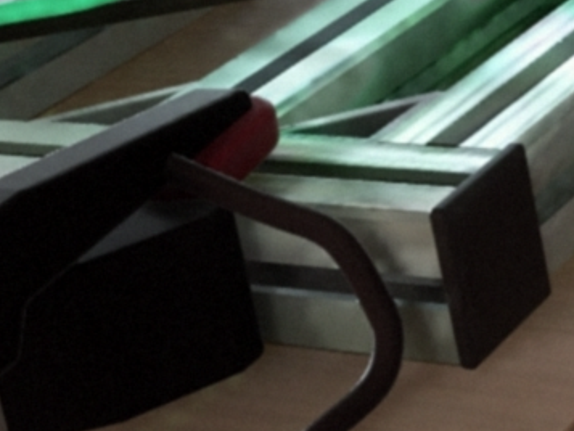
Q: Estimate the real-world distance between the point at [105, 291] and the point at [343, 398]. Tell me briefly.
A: About 5.7 centimeters apart.
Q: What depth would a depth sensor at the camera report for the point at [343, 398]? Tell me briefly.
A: Roughly 49.7 centimeters from the viewpoint.
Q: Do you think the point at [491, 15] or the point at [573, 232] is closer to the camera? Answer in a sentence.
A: The point at [573, 232] is nearer the lens.
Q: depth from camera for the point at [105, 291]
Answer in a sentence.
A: I'd estimate 50.8 centimeters.
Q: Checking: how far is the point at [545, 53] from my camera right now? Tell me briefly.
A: 58.2 centimeters, roughly.
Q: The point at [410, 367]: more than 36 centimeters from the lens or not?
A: yep
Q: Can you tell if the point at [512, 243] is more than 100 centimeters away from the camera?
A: nope
